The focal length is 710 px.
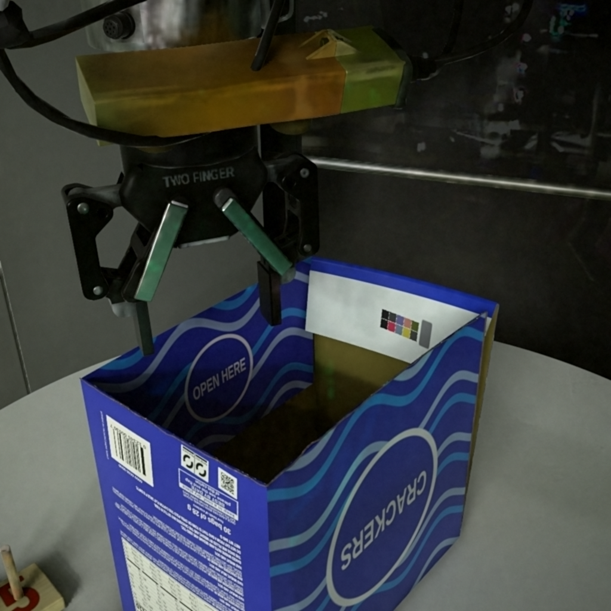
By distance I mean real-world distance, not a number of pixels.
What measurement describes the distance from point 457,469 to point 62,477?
1.264 ft

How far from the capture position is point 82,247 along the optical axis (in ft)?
1.24

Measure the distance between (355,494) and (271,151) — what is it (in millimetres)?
1892

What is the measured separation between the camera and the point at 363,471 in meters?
0.46

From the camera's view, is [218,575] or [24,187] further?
[24,187]

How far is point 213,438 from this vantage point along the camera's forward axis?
22.68 inches

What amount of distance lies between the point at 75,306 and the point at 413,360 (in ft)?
2.83

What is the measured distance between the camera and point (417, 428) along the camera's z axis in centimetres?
50.0

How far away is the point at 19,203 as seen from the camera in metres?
1.11

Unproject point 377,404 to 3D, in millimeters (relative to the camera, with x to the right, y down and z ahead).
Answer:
(45, 61, 444)

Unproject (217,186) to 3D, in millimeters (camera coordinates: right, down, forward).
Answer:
(-49, -66, 395)

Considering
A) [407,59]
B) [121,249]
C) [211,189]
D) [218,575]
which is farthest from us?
[121,249]

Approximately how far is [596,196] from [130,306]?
1724mm

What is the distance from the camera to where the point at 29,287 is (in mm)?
1161

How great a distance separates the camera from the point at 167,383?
1.700 feet

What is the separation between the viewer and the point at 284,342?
61.3 cm

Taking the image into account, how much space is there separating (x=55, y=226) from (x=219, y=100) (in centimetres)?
99.2

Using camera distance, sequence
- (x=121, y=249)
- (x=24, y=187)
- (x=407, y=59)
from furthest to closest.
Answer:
(x=121, y=249), (x=24, y=187), (x=407, y=59)

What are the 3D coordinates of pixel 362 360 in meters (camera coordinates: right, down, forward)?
(0.051, 0.049, 0.634)

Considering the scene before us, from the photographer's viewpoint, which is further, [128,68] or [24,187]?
[24,187]

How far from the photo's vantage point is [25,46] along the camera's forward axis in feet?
0.79

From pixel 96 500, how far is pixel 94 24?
477 millimetres

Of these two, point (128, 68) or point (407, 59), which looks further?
point (407, 59)
